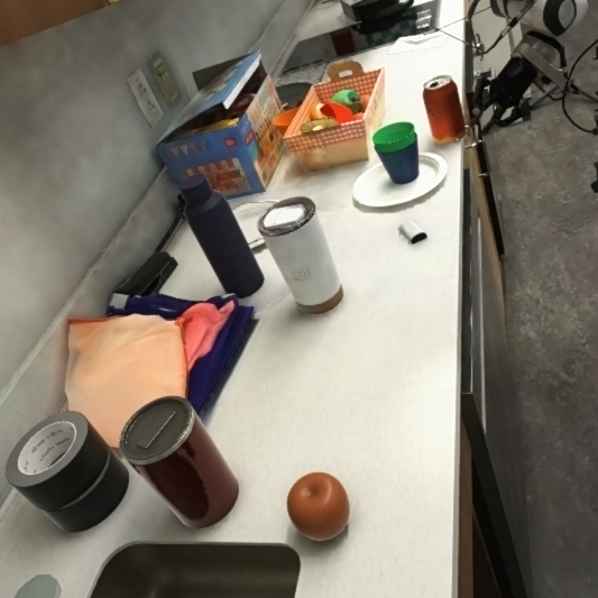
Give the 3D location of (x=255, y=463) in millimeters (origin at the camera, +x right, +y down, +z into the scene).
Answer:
(-54, 203, 765)

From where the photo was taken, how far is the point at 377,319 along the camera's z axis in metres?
0.890

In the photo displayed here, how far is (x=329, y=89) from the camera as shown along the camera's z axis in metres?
1.432

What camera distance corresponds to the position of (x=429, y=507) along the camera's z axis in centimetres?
64.2

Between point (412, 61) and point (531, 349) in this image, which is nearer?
point (412, 61)

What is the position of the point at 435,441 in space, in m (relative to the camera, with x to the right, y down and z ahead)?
(0.154, 0.160, 0.699)

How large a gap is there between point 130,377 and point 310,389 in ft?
0.871

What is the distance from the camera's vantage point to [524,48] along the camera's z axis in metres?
1.292

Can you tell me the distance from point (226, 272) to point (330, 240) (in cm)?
20.2

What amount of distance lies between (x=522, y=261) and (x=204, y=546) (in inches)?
68.21

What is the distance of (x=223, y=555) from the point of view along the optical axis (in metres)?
0.791

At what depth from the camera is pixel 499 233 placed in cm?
195.6

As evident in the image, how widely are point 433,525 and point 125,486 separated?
401 millimetres

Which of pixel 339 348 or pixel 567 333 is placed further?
pixel 567 333

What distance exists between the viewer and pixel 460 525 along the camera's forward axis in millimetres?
713

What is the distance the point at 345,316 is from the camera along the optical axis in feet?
3.013

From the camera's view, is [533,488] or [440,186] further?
[533,488]

